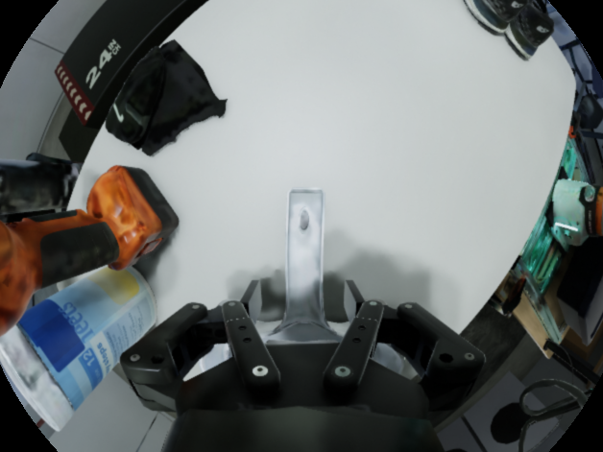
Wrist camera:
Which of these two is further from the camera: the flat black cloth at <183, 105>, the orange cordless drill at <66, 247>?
My answer is the flat black cloth.

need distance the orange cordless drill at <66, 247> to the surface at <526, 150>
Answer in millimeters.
Around 551 mm.

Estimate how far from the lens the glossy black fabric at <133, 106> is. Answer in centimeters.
Estimated at 18.1 cm.

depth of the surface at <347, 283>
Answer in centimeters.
The depth is 14.7 cm.

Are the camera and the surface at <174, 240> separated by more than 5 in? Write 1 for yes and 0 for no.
1

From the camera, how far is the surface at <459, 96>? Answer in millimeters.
It's roughly 215 mm from the lens.

